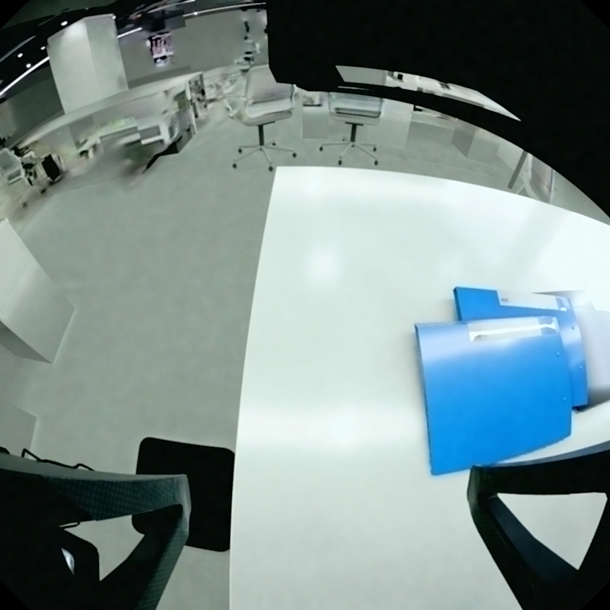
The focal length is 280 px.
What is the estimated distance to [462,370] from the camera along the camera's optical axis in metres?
0.373

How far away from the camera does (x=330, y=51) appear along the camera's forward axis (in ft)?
0.045

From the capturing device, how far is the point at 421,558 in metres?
0.242

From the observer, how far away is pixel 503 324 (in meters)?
0.395

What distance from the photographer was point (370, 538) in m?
0.266

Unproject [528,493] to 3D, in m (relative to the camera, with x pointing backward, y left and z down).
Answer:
(-0.045, -0.058, 0.049)

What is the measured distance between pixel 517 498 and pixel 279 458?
1.224 ft

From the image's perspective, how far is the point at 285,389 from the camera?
390 millimetres

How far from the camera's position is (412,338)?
441 mm

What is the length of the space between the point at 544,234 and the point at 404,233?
1.784 feet

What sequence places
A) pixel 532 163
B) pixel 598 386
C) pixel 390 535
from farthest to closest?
pixel 532 163
pixel 598 386
pixel 390 535

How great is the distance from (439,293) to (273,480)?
0.426 m

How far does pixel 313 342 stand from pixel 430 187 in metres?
0.623

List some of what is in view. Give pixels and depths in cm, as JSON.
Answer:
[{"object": "blue folder", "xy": [469, 369], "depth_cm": 37.2}]

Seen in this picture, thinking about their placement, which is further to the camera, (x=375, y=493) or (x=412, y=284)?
(x=412, y=284)

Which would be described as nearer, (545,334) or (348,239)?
(545,334)

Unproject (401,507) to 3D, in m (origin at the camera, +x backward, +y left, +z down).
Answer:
(-0.289, -0.126, 0.265)

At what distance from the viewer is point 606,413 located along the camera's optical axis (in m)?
0.322
